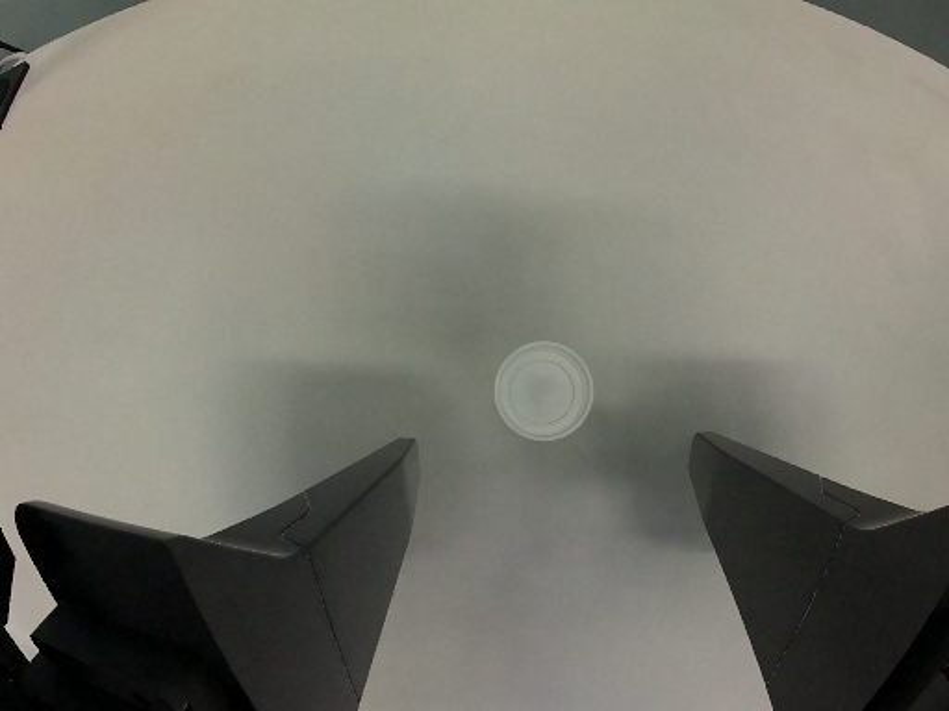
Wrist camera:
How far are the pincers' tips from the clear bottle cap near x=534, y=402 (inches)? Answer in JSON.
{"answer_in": 2.0}
